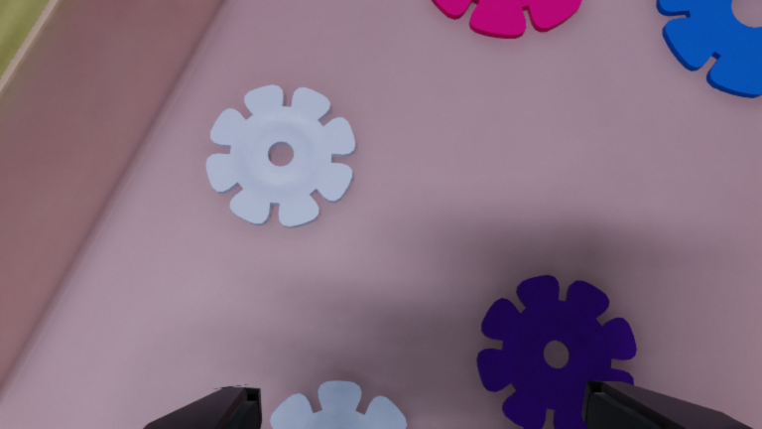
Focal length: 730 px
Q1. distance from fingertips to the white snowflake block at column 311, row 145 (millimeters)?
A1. Approximately 76 millimeters.

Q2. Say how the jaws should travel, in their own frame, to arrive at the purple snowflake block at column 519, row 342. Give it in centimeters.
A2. Right: 2.1 centimeters / down: 2.0 centimeters / forward: 4.8 centimeters.

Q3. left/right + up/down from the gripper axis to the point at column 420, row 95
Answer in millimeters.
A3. Right: 2 millimeters / up: 24 millimeters.

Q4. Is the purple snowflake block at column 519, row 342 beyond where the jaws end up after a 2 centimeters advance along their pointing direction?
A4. Yes.

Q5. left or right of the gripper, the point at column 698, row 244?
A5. Right.

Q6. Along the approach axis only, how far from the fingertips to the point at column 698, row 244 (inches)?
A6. Approximately 2.4 inches.

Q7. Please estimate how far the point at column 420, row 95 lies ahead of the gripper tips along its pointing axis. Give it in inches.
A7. Approximately 3.1 inches.

